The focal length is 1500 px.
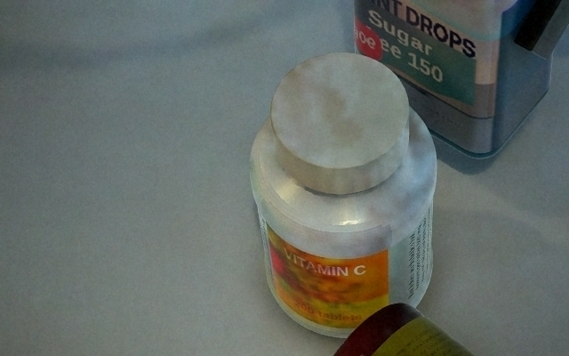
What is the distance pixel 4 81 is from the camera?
55.7cm

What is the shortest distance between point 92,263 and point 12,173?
0.049 metres

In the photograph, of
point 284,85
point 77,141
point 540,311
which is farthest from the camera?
point 77,141

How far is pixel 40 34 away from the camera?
0.568 m

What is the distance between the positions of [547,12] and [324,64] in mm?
68

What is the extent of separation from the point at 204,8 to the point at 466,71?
14.8 centimetres

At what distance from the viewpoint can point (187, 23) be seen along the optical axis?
566mm

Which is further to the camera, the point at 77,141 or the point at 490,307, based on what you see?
the point at 77,141

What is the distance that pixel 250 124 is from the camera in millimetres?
540

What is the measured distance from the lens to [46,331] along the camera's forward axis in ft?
1.650

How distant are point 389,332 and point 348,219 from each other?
3.8 centimetres

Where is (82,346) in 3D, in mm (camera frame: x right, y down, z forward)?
(-68, 56, 499)

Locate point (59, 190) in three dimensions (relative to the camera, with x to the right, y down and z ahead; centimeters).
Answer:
(-8.0, 0.5, 53.1)

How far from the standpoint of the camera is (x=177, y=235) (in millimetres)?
519

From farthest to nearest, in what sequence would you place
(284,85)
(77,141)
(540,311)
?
(77,141) > (540,311) > (284,85)

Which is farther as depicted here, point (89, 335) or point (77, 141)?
point (77, 141)

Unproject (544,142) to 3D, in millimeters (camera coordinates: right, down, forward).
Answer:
(92, -12, 528)

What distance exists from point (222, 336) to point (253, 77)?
0.343 feet

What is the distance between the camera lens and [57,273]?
514 millimetres

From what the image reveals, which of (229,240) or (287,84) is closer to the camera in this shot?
(287,84)

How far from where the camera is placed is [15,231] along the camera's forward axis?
0.524 meters

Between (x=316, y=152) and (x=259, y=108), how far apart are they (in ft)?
0.425

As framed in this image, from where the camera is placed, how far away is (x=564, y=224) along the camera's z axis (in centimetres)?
51.1
